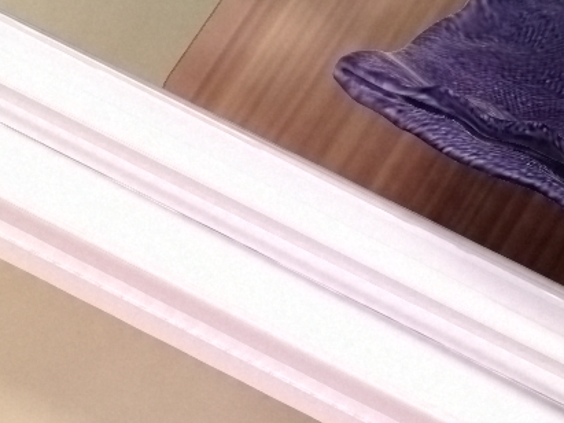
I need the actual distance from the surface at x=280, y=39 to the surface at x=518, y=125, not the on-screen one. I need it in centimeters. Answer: Roughly 9.7cm.
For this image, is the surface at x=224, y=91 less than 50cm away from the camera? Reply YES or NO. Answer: NO.
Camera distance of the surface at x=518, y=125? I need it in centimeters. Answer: Roughly 87.3cm.
